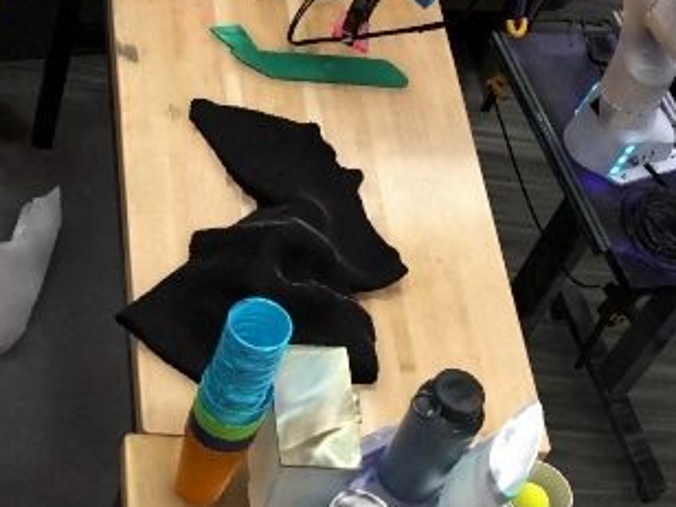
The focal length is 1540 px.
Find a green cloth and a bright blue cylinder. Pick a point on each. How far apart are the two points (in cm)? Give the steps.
Green cloth: at (238, 38), depth ≈ 255.8 cm
Bright blue cylinder: at (264, 330), depth ≈ 182.1 cm
Gap in the image plane ≈ 50.8 cm
Depth gap = 255.8 − 182.1 = 73.7 cm
Straight-line distance = √(gap in the image plane² + depth gap²) = √(50.8² + 73.7²) = 89.5 cm
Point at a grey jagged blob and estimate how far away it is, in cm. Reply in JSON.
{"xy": [12, 275], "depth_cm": 336.5}
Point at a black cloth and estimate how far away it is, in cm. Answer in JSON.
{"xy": [183, 317], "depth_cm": 217.5}
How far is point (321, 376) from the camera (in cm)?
191.7
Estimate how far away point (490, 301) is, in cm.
237.3
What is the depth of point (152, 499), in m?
2.007
